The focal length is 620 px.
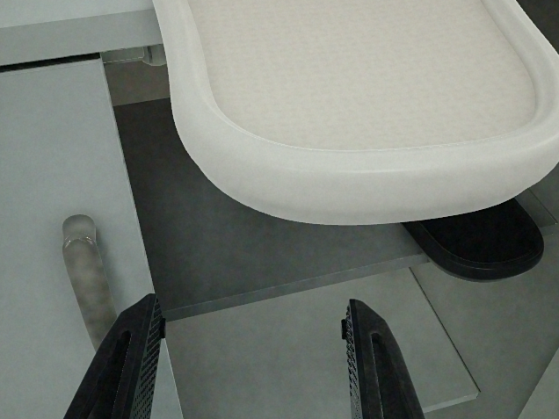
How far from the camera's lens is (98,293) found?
22.0 centimetres

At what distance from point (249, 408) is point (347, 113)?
534mm

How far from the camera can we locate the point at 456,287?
2.053 ft

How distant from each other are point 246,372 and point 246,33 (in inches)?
20.97

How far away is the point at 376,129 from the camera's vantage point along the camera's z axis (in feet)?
0.37

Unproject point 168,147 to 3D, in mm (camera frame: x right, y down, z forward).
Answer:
(-92, -51, 509)

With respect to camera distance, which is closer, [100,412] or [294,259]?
[100,412]

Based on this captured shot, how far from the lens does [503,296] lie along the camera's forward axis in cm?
54.2

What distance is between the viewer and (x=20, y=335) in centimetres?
25.1

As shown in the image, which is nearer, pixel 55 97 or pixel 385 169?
pixel 385 169

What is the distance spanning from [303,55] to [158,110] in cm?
42.8

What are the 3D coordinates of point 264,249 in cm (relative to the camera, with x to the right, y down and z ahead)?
(-1.0, 2.8, 42.8)

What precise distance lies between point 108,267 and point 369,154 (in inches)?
6.47

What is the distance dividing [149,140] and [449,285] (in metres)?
0.34

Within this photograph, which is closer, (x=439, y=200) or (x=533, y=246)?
(x=439, y=200)

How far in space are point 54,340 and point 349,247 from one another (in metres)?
0.23

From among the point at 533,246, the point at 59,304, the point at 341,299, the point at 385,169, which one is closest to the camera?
the point at 385,169

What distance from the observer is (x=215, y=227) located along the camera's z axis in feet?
1.46

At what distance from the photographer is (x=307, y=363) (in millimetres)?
641

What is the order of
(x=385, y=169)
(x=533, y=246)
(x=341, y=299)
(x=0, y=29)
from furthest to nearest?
(x=341, y=299) → (x=533, y=246) → (x=0, y=29) → (x=385, y=169)

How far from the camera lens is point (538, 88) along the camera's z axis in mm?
117

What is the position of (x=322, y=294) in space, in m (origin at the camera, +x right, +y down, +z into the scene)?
(0.049, 0.097, 0.705)

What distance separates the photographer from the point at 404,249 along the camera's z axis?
0.43 metres
